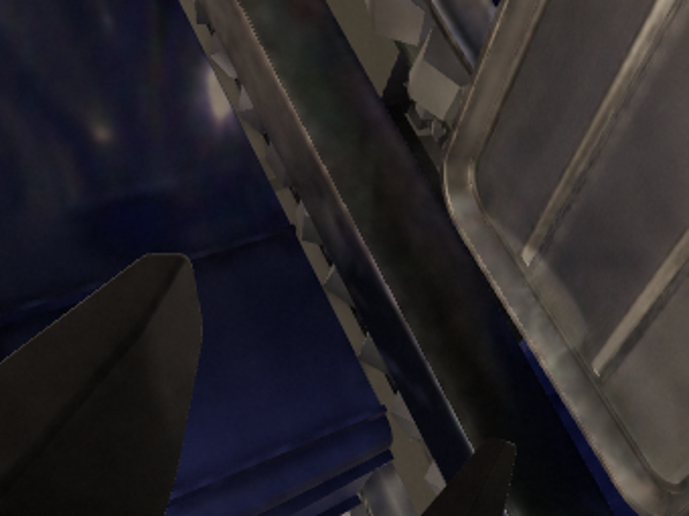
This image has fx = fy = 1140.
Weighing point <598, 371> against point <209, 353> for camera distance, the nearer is point <598, 371>.
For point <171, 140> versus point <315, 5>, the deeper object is point <171, 140>.
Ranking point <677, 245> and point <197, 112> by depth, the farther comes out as point <197, 112>.
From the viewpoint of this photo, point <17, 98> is 0.604 m away.
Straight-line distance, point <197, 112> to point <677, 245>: 0.362 m.
